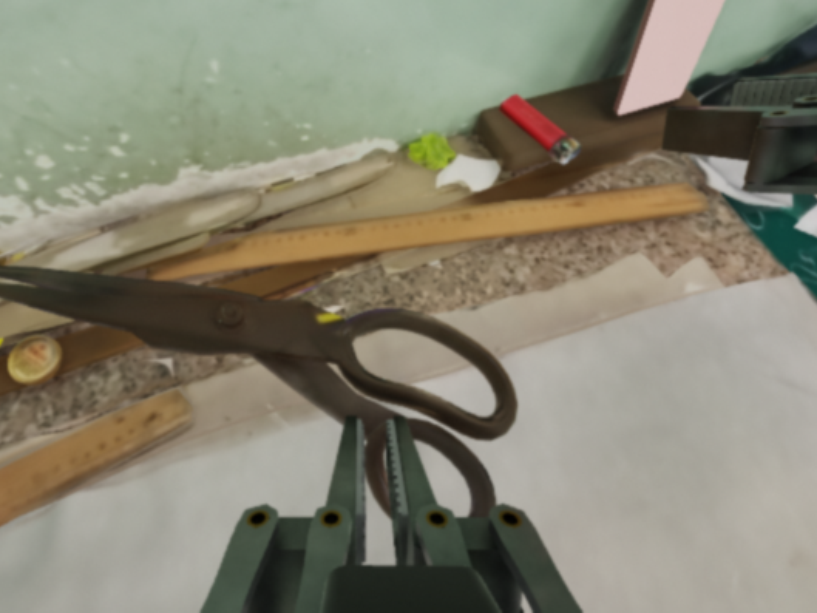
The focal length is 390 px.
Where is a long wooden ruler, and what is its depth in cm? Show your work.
Position in the image: (450, 224)
Opposite edges: (171, 261), (703, 194)
Size in the image = sqrt((703 - 171)**2 + (261 - 194)**2) = 536 px
Physical size ~ 46.8 cm
Distance = focal length * physical size / size in the image = 390 * 46.8 / 536 = 34.1 cm
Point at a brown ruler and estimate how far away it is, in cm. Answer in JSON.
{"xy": [511, 189], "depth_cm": 36.0}
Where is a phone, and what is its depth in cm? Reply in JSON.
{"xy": [666, 42], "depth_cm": 32.0}
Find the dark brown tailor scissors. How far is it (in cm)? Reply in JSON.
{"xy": [176, 321], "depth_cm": 19.0}
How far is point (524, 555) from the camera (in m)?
0.096
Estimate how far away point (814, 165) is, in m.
0.178
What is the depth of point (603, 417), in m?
0.277
